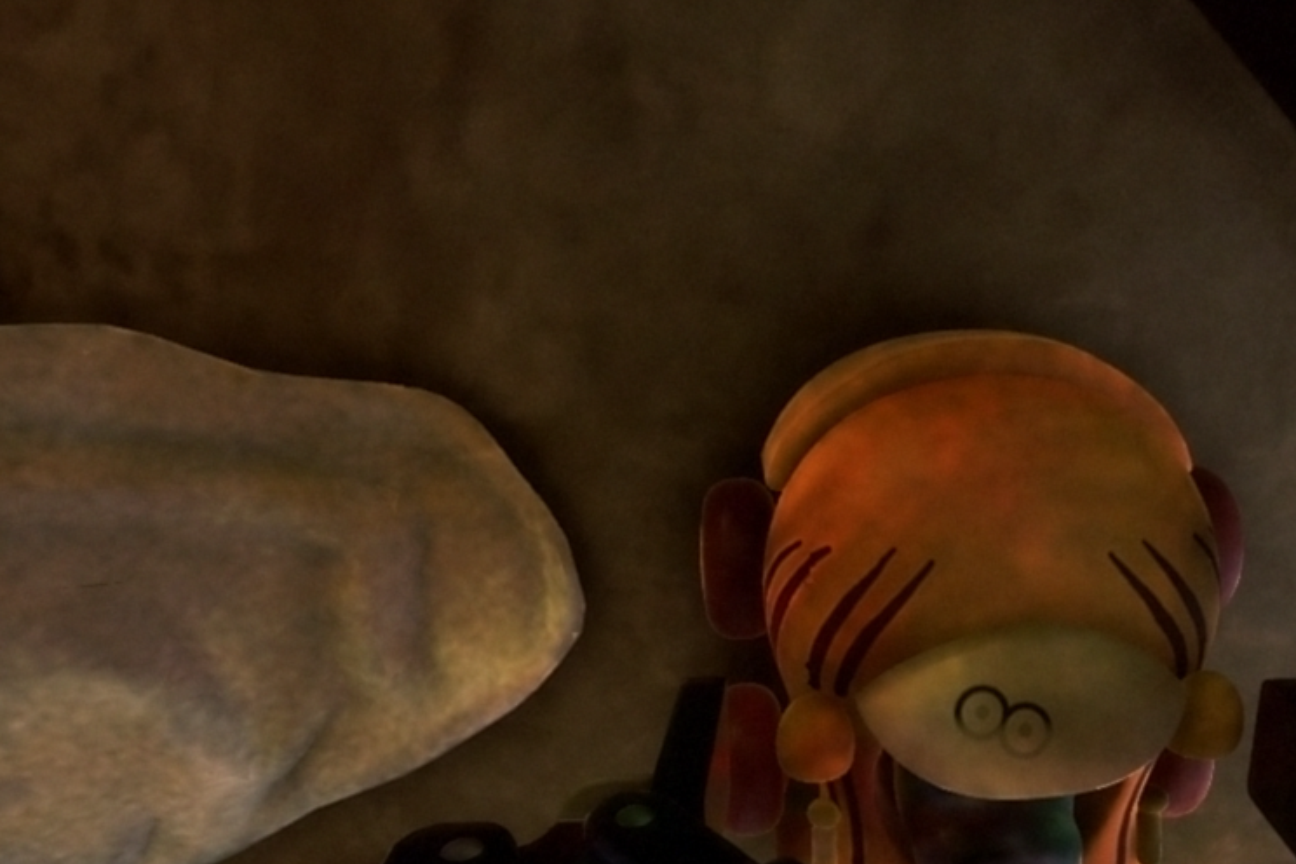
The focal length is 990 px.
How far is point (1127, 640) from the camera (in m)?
0.149
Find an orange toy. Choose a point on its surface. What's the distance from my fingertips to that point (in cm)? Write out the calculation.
Where the fingertips would meet: at (976, 697), depth ≈ 17.3 cm
Orange toy: at (910, 593), depth ≈ 14.7 cm
Ahead = object depth - fingertip depth = 14.7 - 17.3 = -2.6 cm
Right of the fingertips ≈ -1.4 cm
Down from the fingertips ≈ -1.9 cm
Distance = sqrt(ahead^2 + right^2 + down^2) = sqrt((-2.6)^2 + (-1.4)^2 + (-1.9)^2) = 3.5 cm
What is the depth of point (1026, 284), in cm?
18.8
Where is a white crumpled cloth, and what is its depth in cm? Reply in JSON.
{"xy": [60, 655], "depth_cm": 16.1}
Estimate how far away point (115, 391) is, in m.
0.160
